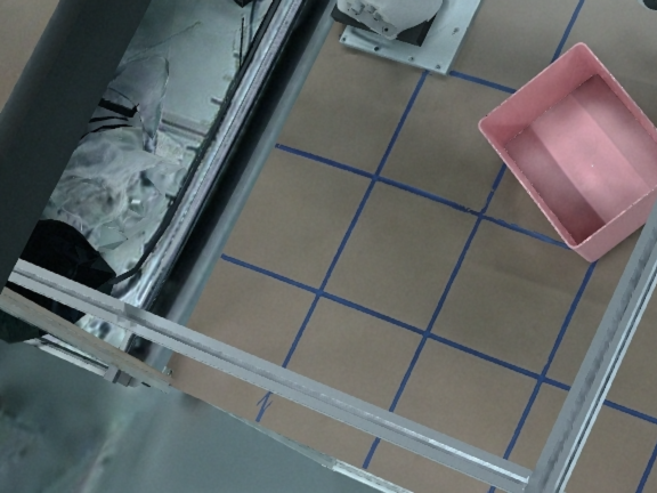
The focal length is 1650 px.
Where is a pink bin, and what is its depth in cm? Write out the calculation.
Pixel: (591, 202)
Endpoints: (529, 81), (642, 224)
Apparent span = sqrt((642 - 529)**2 + (224 - 81)**2) = 182 px
Physical span ~ 33.4 cm
Distance = focal length * physical span / apparent span = 1650 * 33.4 / 182 = 302.8 cm
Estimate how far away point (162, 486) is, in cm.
400.9
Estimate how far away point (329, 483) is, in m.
3.844
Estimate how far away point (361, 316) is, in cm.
300.3
